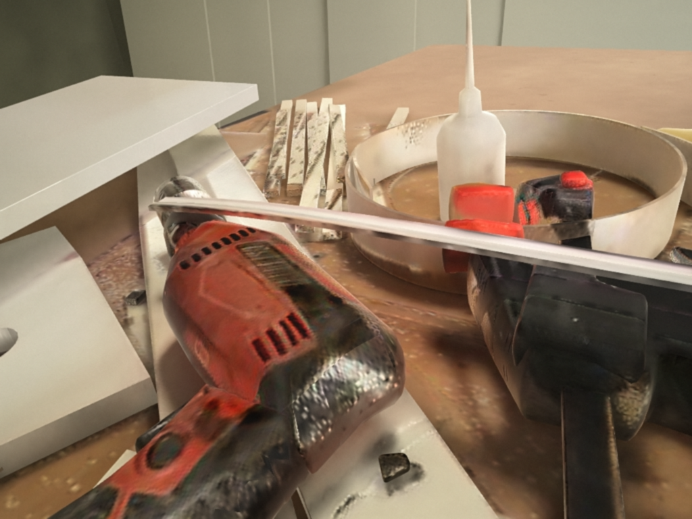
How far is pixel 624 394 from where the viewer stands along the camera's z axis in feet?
0.70

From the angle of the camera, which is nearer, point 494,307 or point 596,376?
point 596,376

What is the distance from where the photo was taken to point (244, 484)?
175mm

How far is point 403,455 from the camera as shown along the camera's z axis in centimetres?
20.4

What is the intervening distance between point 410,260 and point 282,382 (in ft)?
0.56

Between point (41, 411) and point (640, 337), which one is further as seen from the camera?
point (41, 411)

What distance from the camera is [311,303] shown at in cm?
21.7

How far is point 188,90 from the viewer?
553 mm

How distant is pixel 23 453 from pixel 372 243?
0.749ft

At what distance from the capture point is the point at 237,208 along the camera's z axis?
0.29m

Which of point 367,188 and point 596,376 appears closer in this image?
point 596,376

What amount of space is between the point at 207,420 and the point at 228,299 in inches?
2.18

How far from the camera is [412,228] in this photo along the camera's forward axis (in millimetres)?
252

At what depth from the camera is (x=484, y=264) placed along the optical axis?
0.909 ft

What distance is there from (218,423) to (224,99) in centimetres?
39.8

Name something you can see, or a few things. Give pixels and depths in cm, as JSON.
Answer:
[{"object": "red corded drill", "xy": [309, 345], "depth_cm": 19.9}, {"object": "long white trim strip", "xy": [456, 240], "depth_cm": 23.6}, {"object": "white plastic bottle", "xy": [458, 147], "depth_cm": 36.9}, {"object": "large white board", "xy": [70, 134], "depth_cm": 44.8}]

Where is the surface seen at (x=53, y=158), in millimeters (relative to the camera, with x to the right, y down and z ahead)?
(-218, -75, 402)

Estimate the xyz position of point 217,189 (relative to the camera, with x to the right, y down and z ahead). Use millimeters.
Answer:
(-111, -60, 465)
